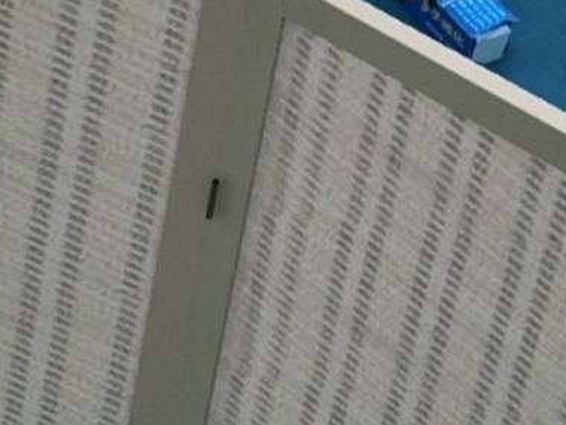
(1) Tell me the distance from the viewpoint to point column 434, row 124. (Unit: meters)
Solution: roughly 2.93 metres
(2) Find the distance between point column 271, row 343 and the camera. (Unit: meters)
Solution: roughly 3.20 metres
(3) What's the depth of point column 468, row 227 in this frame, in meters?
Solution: roughly 2.98 metres
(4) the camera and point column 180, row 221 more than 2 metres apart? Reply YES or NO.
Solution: YES
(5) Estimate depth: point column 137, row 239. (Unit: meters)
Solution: roughly 3.19 metres
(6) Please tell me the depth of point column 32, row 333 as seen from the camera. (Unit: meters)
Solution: roughly 3.31 metres
